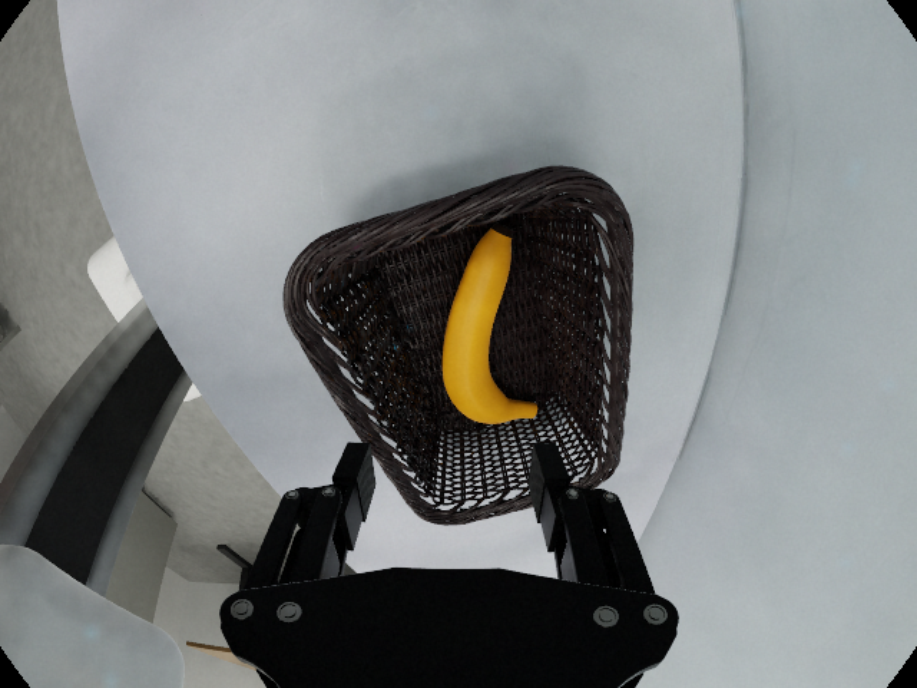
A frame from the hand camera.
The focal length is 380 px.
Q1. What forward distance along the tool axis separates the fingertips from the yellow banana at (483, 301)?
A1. 17.3 cm

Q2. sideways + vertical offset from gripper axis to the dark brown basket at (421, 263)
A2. 2.6 cm to the left, then 4.7 cm up

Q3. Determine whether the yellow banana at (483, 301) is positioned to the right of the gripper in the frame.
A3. Yes

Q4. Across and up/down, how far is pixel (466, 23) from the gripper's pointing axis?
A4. 0.8 cm to the right, then 22.5 cm up

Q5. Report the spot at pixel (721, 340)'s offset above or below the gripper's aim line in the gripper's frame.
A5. 4.2 cm down

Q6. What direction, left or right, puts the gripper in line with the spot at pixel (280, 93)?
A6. Left

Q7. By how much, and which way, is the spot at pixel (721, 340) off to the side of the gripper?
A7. 33.3 cm to the right

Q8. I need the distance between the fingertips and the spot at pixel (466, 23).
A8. 27.1 cm

